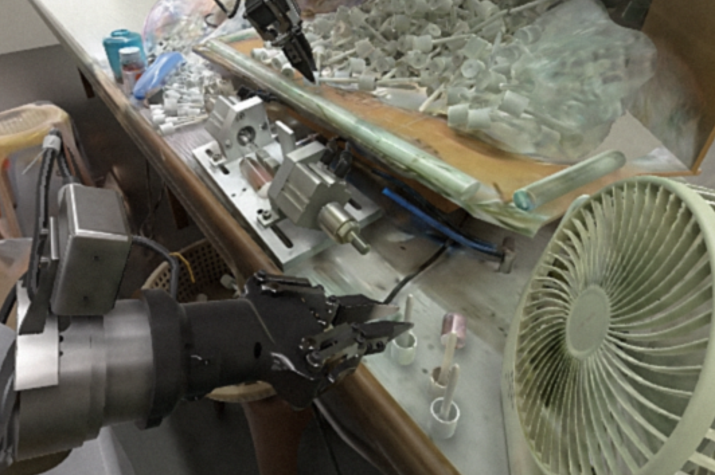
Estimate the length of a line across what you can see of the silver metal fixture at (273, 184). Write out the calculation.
True size ≈ 14.0 cm
Edge pixels: (237, 214), (330, 140)
Size in pixels = sqrt((330 - 237)^2 + (214 - 140)^2) = 119 px
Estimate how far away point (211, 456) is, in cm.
99.7
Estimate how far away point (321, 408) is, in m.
0.387
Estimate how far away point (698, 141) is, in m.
0.393
